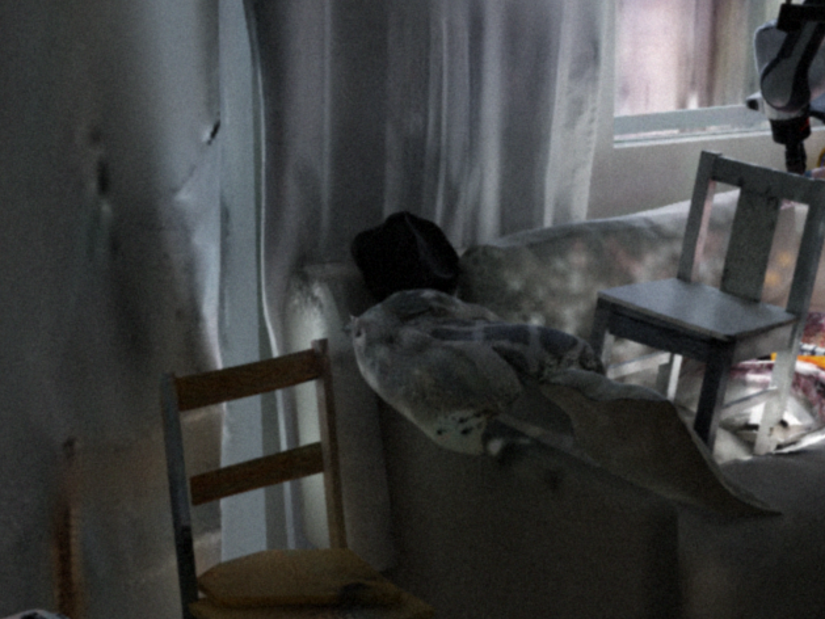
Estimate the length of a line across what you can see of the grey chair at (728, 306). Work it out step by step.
Actual size ≈ 30.8 cm
Edges: (634, 284), (805, 324)
Size in the image = √((805 - 634)² + (324 - 284)²) = 176 px
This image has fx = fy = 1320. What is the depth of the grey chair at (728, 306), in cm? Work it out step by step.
Distance = focal length · actual size / size in the image = 1320 · 30.8 / 176 = 231.0 cm
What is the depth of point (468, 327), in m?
2.127
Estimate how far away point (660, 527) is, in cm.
188.0
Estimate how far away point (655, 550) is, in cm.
188.0
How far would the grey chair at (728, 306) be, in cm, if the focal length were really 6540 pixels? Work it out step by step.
Distance = focal length · actual size / size in the image = 6540 · 30.8 / 176 = 1144.5 cm
